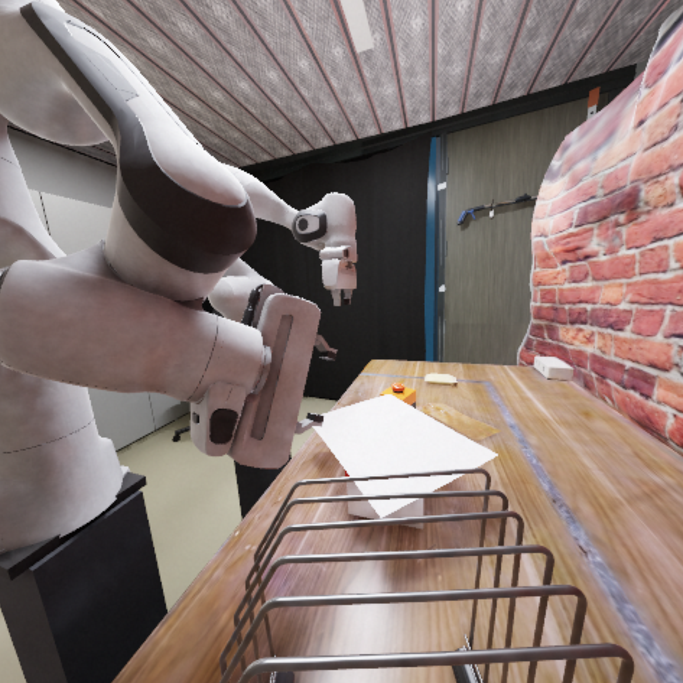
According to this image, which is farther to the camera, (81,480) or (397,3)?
(397,3)

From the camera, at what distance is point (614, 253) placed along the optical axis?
2.232 ft

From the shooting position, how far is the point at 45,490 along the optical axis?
387 mm

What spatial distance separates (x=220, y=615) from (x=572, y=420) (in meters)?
0.783

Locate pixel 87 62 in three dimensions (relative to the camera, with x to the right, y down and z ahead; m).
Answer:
(-0.192, -0.211, 0.190)

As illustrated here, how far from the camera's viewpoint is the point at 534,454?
1.709 ft

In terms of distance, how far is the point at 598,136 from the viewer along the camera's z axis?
741mm

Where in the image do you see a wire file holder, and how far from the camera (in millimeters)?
(467,672), 232 millimeters

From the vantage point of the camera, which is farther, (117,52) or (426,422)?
(426,422)

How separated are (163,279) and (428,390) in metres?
0.798

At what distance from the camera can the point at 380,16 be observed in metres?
1.130

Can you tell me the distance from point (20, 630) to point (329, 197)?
97.2 centimetres

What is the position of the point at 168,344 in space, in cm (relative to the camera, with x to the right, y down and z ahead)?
(-13.9, 0.1, 21.0)

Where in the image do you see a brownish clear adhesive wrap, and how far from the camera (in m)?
(452, 419), 0.666 m

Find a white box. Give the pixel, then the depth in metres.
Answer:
(558, 370), 0.866 metres

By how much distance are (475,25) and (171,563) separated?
2949 mm

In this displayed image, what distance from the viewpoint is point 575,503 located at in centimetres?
40.6

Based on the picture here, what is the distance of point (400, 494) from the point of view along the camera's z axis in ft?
0.579

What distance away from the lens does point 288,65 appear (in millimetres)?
1376

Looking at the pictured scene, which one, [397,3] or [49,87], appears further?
[397,3]
